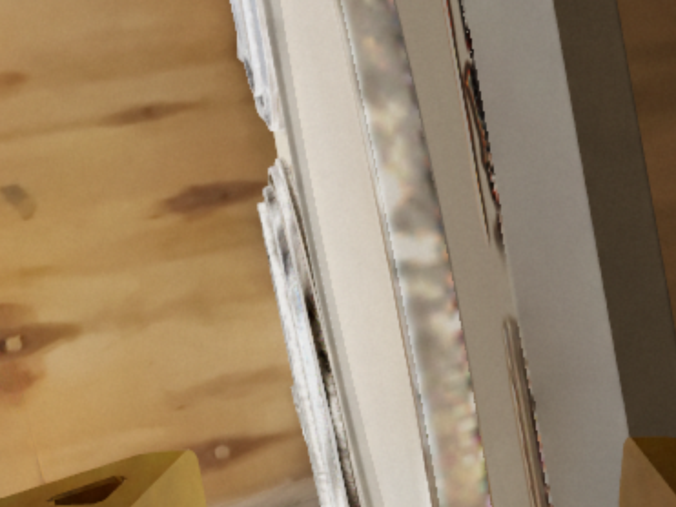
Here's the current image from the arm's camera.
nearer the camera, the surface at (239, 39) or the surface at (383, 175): the surface at (383, 175)
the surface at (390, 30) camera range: 72 mm
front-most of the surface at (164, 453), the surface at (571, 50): the surface at (164, 453)
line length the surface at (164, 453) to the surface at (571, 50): 202 mm
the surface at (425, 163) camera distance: 71 mm
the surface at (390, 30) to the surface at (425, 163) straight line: 14 mm
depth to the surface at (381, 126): 71 mm
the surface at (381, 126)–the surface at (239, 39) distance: 702 mm
